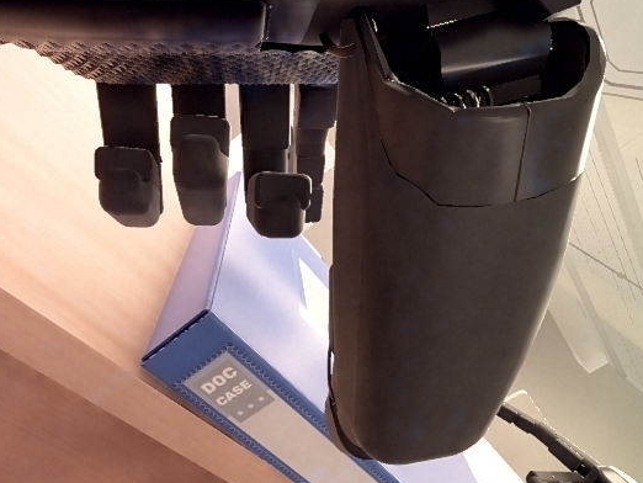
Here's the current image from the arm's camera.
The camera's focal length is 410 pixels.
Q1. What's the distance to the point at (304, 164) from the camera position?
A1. ~18.1 cm

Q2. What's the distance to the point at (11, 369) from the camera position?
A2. ~53.1 cm

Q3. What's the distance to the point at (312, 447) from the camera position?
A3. ~18.0 cm

